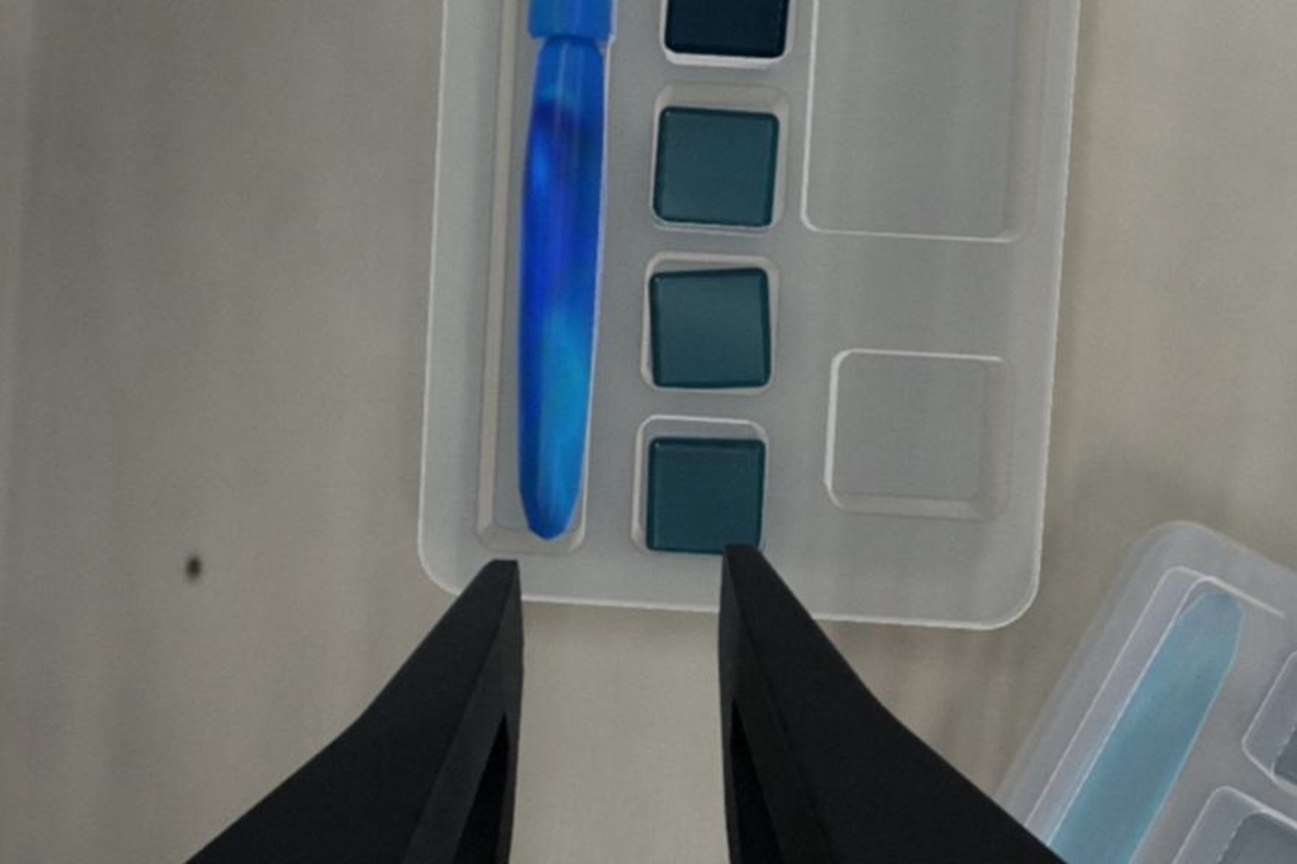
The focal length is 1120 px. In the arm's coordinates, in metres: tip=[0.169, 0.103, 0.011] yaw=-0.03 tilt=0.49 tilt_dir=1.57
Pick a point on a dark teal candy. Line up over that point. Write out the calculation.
Dark teal candy: pixel (714, 174)
Where the gripper would land: (632, 479)
Offset right in the picture ≈ 0.013 m
Offset up in the picture ≈ 0.050 m
Picture right, in the arm's axes = (cos(yaw), sin(yaw)) = (cos(-0.03), sin(-0.03)) = (1.000, -0.030)
Picture up, in the arm's axes = (-sin(yaw), cos(yaw)) = (0.030, 1.000)
Move = offset right * picture right + offset up * picture up = 0.013 * (1.000, -0.030) + 0.050 * (0.030, 1.000) = (0.014, 0.050) m
Goal = tip + move = (0.169, 0.103) + (0.014, 0.050) = (0.183, 0.153) m
Distance to move = sqrt(0.014^2 + 0.050^2) = 0.052 m
Lined up already (within 0.02 m)? 0.052 >= 0.02, so no
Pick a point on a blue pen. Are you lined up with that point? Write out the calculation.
Blue pen: pixel (554, 202)
Where the gripper would land: (632, 479)
Offset right in the picture ≈ -0.012 m
Offset up in the picture ≈ 0.046 m
Picture right, in the arm's axes = (cos(yaw), sin(yaw)) = (cos(-0.03), sin(-0.03)) = (1.000, -0.030)
Picture up, in the arm's axes = (-sin(yaw), cos(yaw)) = (0.030, 1.000)
Move = offset right * picture right + offset up * picture up = -0.012 * (1.000, -0.030) + 0.046 * (0.030, 1.000) = (-0.011, 0.046) m
Goal = tip + move = (0.169, 0.103) + (-0.011, 0.046) = (0.158, 0.149) m
Distance to move = sqrt((-0.011)^2 + 0.046^2) = 0.047 m
Lined up (within 0.02 m)? 0.047 >= 0.02, so no
